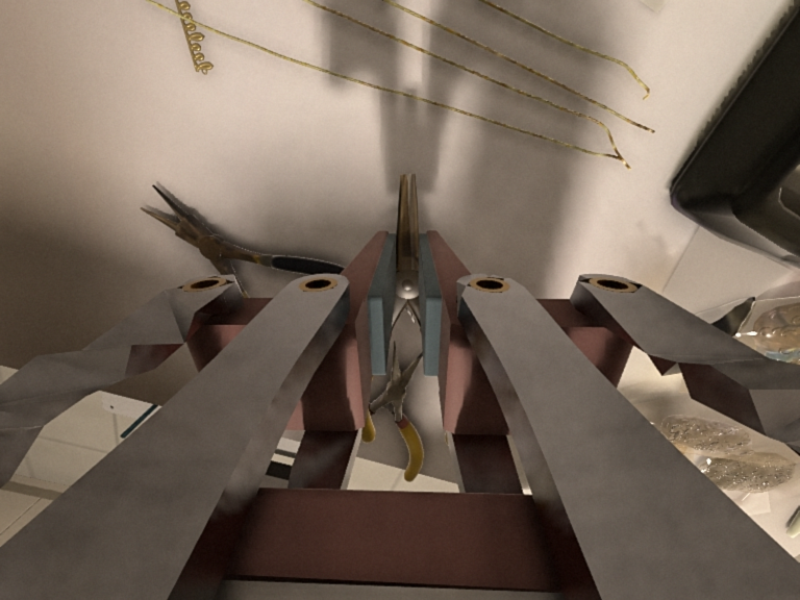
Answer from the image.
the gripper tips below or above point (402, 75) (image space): Below.
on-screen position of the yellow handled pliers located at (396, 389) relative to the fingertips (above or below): Below.
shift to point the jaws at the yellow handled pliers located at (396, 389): Left 0.7 cm and down 10.1 cm.
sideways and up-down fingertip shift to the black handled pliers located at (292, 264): Left 6.2 cm and down 1.4 cm.
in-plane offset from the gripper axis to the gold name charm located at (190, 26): Left 9.1 cm and up 8.5 cm.
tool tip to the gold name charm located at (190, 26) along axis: 4.4 cm.
